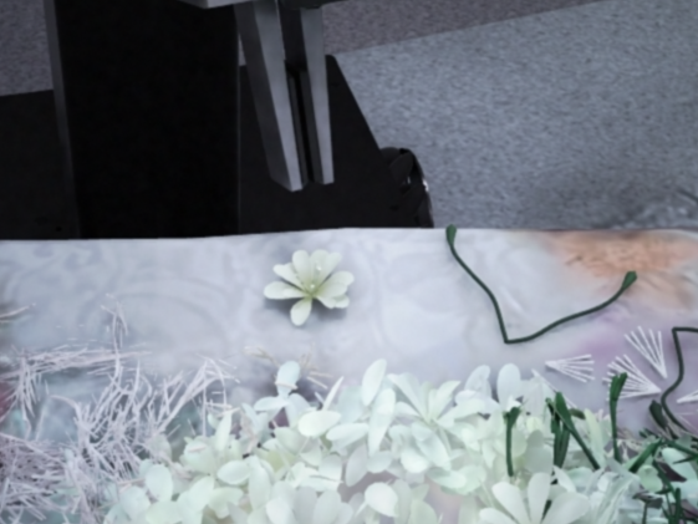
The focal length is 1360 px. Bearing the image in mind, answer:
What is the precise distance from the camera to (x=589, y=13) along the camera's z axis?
2182 mm

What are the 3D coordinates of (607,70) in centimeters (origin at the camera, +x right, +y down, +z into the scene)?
(39.5, -29.2, 206.9)

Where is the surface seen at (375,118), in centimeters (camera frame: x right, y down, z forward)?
(3.7, -20.5, 195.1)

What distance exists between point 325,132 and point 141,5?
0.572 metres

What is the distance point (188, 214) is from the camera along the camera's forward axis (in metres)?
1.177

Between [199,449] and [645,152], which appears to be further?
[645,152]

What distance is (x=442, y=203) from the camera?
1.824 m

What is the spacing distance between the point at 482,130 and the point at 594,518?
159.7 centimetres

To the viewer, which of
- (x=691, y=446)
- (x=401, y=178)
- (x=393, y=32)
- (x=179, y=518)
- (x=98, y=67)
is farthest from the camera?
(x=393, y=32)

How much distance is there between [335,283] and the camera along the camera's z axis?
0.517m

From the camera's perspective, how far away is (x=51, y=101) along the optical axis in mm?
1509

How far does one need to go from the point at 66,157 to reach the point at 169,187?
0.324 feet

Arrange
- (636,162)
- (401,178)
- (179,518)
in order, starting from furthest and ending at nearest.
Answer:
(636,162) → (401,178) → (179,518)

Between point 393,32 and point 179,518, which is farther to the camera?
point 393,32

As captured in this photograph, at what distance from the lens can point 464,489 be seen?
0.384 m

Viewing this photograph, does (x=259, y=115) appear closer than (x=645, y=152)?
Yes

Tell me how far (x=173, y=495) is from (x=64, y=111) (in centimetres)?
71.9

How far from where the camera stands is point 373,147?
4.859 ft

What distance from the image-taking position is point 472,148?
191.3 centimetres

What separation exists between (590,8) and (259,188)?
969 millimetres

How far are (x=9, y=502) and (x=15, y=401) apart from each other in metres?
0.058

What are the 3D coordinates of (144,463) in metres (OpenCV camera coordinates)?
(-0.065, 0.065, 0.440)

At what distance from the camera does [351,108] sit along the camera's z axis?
152.9cm
